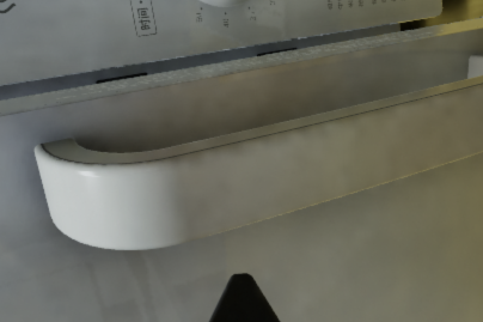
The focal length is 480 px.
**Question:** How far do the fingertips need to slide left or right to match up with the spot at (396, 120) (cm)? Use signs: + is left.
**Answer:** -4.2

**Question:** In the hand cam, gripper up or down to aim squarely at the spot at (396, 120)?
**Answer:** up

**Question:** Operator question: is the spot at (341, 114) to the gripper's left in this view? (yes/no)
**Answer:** No

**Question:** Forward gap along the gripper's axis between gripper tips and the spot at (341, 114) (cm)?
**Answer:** 3.2

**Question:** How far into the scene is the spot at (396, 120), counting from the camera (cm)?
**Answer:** 13.0

